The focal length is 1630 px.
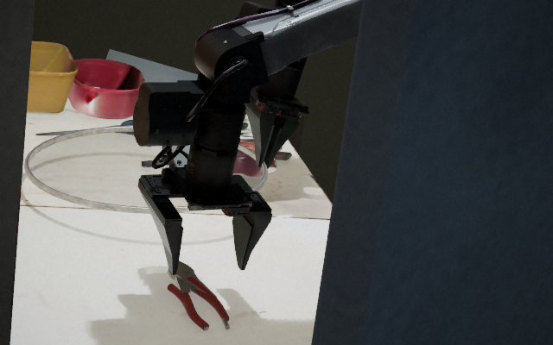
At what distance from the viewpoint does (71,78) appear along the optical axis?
2634 mm

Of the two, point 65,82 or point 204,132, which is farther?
point 65,82

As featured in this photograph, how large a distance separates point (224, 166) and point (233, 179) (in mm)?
54

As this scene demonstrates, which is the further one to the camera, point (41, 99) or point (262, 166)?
point (41, 99)

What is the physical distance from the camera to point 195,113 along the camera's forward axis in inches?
73.21

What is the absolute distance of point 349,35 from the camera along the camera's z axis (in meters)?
1.94

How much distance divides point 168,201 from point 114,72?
89.4 centimetres

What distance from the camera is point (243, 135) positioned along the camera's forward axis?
104.66 inches

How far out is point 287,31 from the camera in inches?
74.82

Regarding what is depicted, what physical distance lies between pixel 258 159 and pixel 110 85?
1.773 feet

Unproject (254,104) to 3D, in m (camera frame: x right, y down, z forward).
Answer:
(-0.032, -0.099, 2.365)

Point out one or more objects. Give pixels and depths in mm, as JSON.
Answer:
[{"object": "red handled slip joint pliers", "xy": [184, 277], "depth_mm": 2060}]

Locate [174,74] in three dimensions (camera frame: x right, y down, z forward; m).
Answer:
(-0.192, -0.184, 3.048)

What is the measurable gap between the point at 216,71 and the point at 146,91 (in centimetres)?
8.5

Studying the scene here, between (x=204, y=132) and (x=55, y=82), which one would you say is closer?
(x=204, y=132)

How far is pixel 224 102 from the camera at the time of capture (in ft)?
6.17

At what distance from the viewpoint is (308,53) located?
1925mm

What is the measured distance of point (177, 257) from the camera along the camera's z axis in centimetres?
194.6
